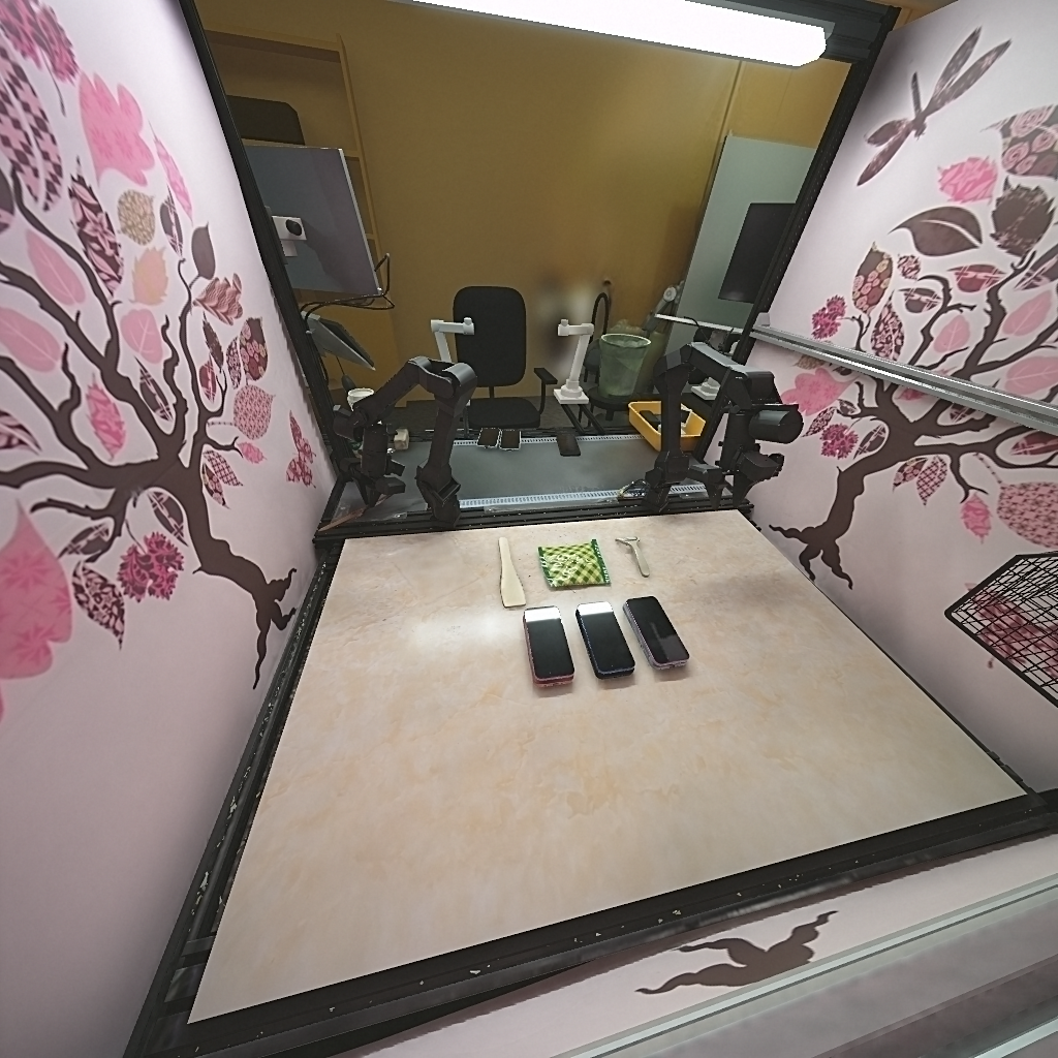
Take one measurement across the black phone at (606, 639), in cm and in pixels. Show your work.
Real size ≈ 14.4 cm
Edge pixels: (594, 602), (617, 671)
Size in the image = √((617 − 594)² + (671 − 602)²) = 73 px
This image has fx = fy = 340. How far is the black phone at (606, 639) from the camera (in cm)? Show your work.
Depth = focal length × real size / size in the image = 340 × 14.4 / 73 = 67.1 cm
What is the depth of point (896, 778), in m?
0.514
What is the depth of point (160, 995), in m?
0.363
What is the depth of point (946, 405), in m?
0.612
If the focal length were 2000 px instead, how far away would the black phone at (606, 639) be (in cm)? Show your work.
Depth = focal length × real size / size in the image = 2000 × 14.4 / 73 = 394.5 cm
